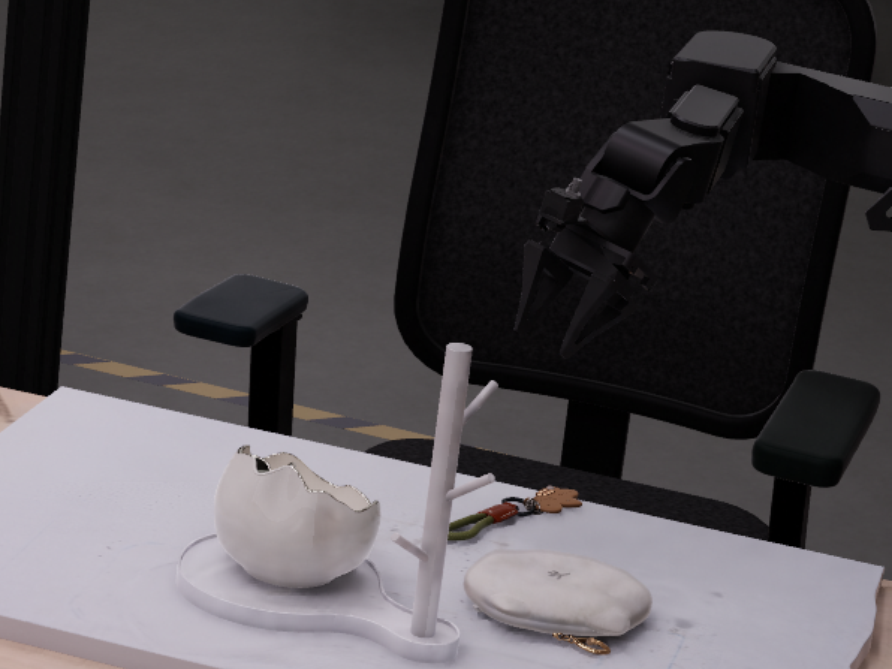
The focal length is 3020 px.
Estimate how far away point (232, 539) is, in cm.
242.1
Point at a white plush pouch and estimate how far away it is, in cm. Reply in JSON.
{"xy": [517, 600], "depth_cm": 243.0}
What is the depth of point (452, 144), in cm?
330.5
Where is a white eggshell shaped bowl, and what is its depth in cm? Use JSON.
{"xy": [340, 523], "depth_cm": 239.8}
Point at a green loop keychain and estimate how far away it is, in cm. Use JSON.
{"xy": [548, 496], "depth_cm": 271.9}
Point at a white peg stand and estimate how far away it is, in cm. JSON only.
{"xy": [355, 591], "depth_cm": 245.4}
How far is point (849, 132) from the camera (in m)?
2.801
